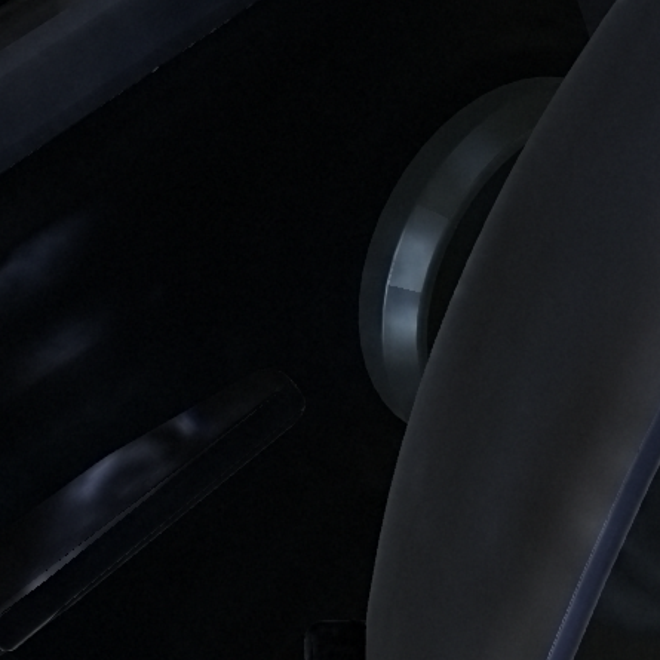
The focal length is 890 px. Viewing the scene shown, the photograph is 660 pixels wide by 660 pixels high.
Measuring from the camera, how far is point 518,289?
0.234 ft

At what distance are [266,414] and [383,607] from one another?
40 millimetres

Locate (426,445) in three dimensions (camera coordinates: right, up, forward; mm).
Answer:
(9, -10, 81)

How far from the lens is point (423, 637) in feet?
0.24

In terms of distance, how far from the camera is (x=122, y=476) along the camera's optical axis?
0.387ft

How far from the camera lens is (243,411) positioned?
4.66 inches

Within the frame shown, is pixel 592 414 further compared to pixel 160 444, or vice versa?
pixel 160 444

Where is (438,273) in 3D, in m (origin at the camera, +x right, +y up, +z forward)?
(0.021, 0.011, 0.175)

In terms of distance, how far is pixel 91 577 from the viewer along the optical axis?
0.11 meters

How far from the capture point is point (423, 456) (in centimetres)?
8.1

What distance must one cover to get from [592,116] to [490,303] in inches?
0.68

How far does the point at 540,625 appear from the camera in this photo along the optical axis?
0.188ft

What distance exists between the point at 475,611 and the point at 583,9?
106mm

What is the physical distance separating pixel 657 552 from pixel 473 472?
0.416 ft

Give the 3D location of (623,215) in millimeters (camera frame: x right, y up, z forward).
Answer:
(20, 8, 61)

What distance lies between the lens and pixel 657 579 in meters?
0.18

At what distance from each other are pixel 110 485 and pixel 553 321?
0.07m

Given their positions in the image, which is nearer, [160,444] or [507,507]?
[507,507]

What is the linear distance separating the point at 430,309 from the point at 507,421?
112mm

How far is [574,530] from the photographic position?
56 mm
